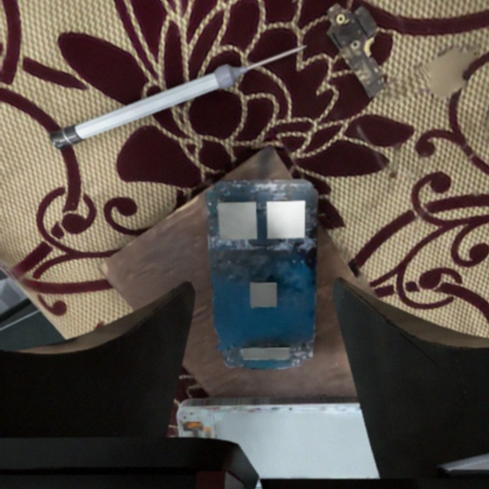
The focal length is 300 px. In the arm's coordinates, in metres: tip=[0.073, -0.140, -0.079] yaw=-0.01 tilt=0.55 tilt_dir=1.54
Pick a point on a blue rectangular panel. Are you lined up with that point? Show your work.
Blue rectangular panel: at (256, 284)
Spot straight below the gripper: (262, 264)
Error right in the picture ≈ -0.003 m
Error up in the picture ≈ -0.011 m
Picture right, in the arm's axes = (cos(yaw), sin(yaw)) = (cos(-0.01), sin(-0.01)) = (1.000, -0.010)
Picture up, in the arm's axes = (-sin(yaw), cos(yaw)) = (0.010, 1.000)
Move = error right * picture right + error up * picture up = -0.003 * (1.000, -0.010) + (-0.011) * (0.010, 1.000) = (-0.003, -0.011) m
Goal = tip + move = (0.073, -0.140) + (-0.003, -0.011) = (0.070, -0.151) m
Length of the move = sqrt((-0.003)^2 + (-0.011)^2) = 0.011 m
Lined up (within 0.02 m)? 0.011 < 0.02, so yes
